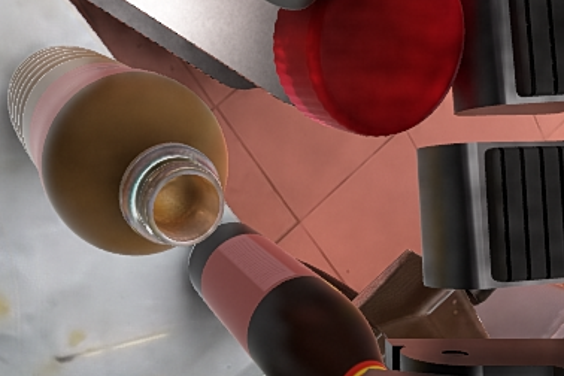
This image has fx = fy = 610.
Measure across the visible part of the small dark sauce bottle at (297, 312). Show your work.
Real size ≈ 6.7 cm
Edges: (252, 358), (328, 282)
Size in the image = sqrt((328 - 252)^2 + (358 - 282)^2) = 107 px
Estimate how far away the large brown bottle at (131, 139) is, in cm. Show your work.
Real size ≈ 6.8 cm
Edges: (41, 183), (206, 104)
Size in the image = sqrt((206 - 41)^2 + (183 - 104)^2) = 183 px
Distance from the camera = focal length * real size / size in the image = 610 * 6.8 / 183 = 22.7 cm
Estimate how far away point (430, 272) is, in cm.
9.8
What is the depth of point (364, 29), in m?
0.09
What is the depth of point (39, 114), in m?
0.27
